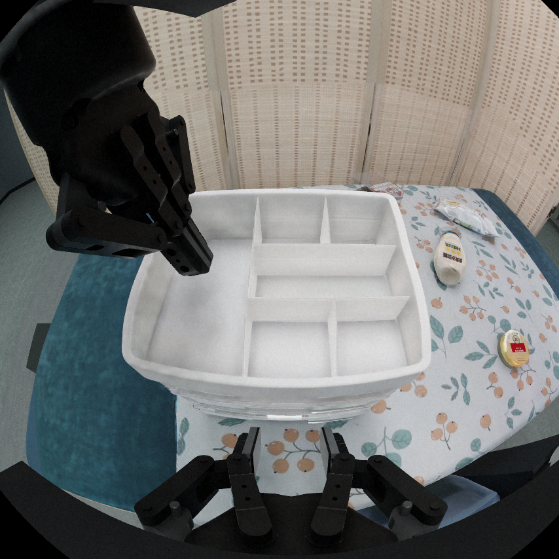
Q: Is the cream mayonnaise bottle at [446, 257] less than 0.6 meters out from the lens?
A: Yes.
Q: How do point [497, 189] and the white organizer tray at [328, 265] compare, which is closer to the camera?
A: The white organizer tray at [328, 265].
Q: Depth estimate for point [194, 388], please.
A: 0.163 meters.
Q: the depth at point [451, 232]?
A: 0.473 meters.
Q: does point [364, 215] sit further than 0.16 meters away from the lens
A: Yes.
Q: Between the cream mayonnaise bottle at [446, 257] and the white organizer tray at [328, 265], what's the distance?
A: 0.365 meters.
